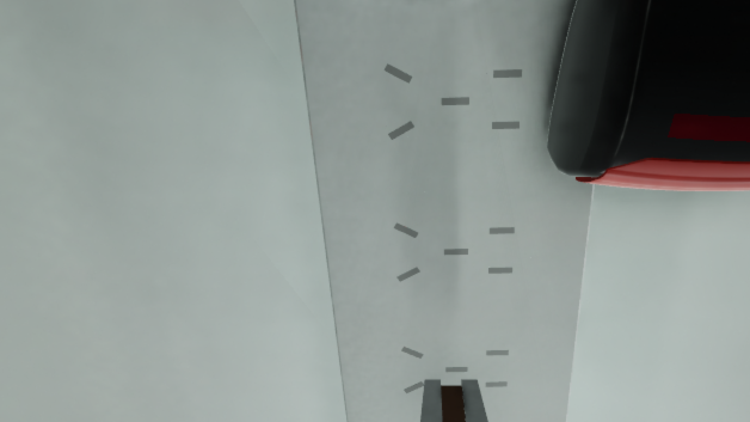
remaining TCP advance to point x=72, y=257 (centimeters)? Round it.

3

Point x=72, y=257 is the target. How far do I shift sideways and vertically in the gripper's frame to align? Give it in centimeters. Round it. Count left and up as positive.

10, 3

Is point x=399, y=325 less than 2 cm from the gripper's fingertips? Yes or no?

no

